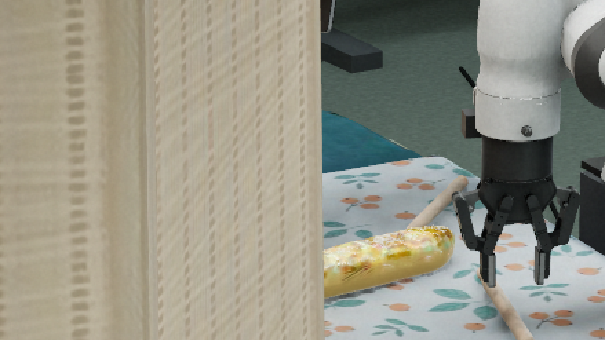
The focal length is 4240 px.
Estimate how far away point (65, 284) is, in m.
3.15
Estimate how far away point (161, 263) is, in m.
3.22
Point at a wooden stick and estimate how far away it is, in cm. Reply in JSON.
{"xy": [495, 293], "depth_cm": 457.9}
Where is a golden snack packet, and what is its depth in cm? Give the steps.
Location: (356, 259)
Endpoints: (382, 235), (393, 282)
Size in the image = sqrt((393 - 382)^2 + (282 - 235)^2) = 48 px
Real size ≈ 5.5 cm
Depth = focal length * real size / size in the image = 4240 * 5.5 / 48 = 485.8 cm
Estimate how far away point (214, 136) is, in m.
3.34
